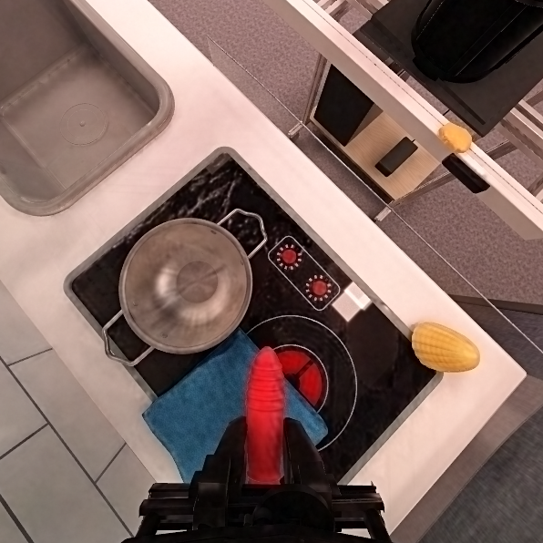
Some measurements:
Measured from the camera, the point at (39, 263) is 19.3 cm away.
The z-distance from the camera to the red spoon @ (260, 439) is 14.3 cm.
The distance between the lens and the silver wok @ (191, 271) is 19.4 cm.
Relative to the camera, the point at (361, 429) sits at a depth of 20.5 cm.
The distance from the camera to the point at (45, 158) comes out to 25.1 cm.
